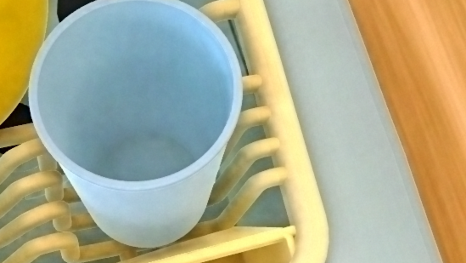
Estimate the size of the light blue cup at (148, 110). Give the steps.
Actual size ≈ 4.7 cm
Edge pixels: (62, 168), (235, 53)
Apparent size = sqrt((235 - 62)^2 + (168 - 53)^2) = 208 px
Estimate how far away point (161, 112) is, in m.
0.345
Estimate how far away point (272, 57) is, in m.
0.334
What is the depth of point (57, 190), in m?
0.339
